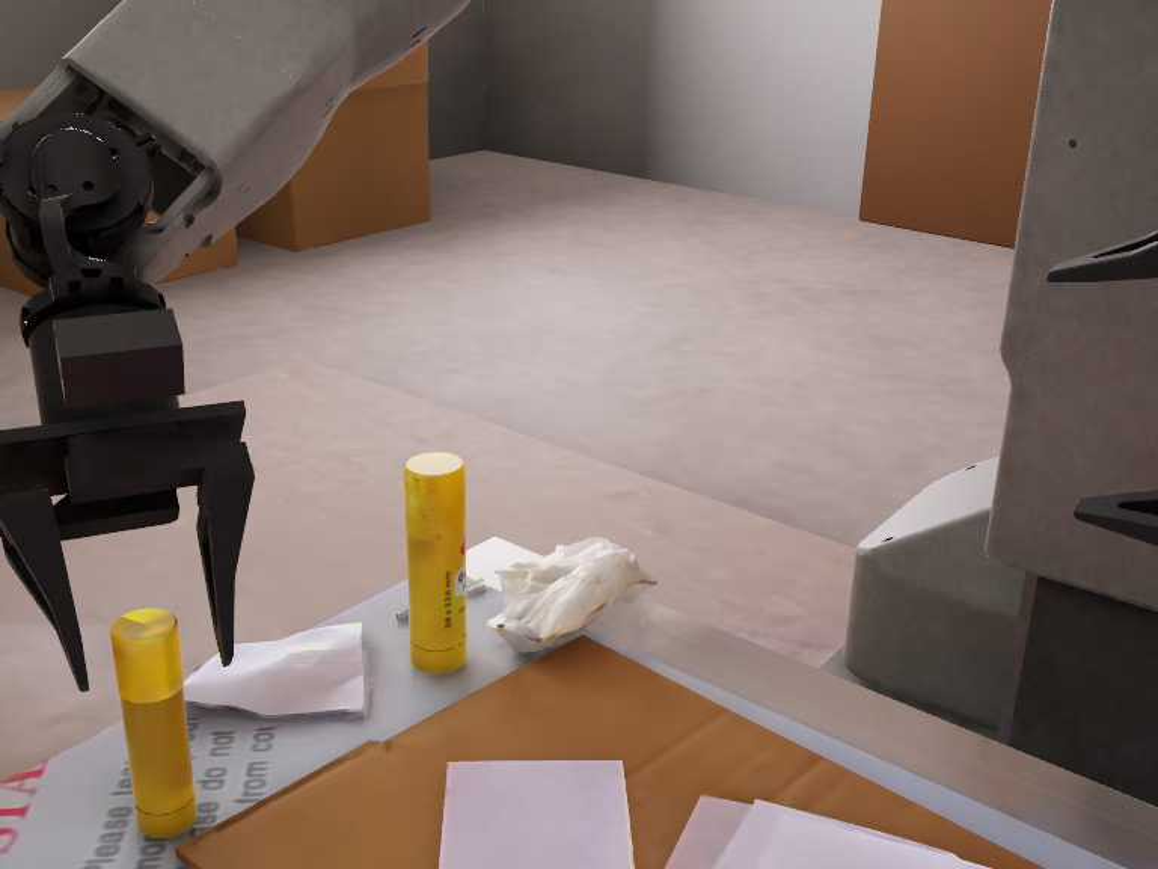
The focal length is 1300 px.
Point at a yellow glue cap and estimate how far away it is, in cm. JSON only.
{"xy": [159, 661], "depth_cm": 51.7}
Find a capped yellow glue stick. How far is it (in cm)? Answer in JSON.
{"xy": [430, 623], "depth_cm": 65.6}
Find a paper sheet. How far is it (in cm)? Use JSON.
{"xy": [712, 818], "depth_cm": 55.7}
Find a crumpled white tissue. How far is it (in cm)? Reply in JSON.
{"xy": [539, 611], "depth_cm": 68.2}
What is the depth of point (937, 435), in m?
2.24
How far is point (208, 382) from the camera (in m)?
2.40
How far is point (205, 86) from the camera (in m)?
0.60
